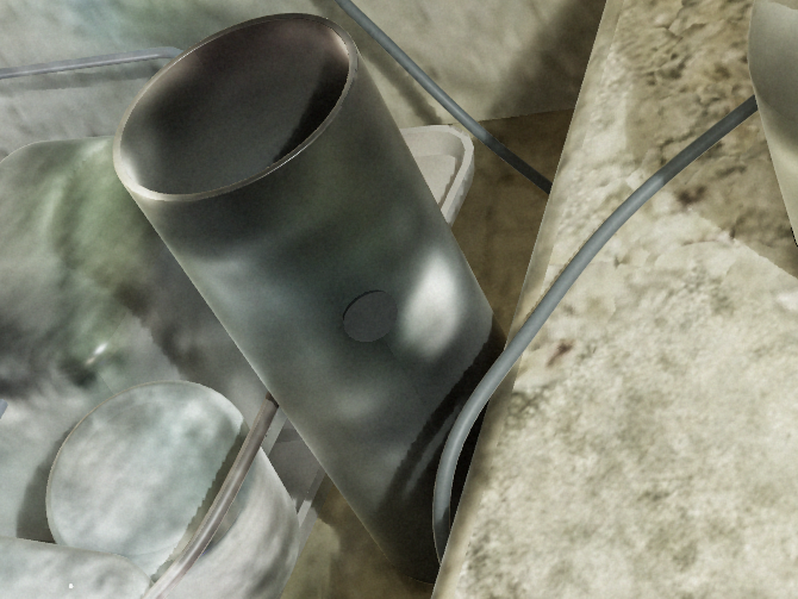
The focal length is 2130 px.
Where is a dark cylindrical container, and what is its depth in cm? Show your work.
Position in the image: (220, 139)
Edges: (247, 360), (446, 220)
Size in pixels = √((446 − 247)² + (360 − 220)²) = 243 px
True size ≈ 8.1 cm
Distance from the camera = focal length × true size ÷ size in pixels = 2130 × 8.1 ÷ 243 = 71.0 cm
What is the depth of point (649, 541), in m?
0.617
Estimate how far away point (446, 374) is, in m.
0.718
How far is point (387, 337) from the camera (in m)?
0.696
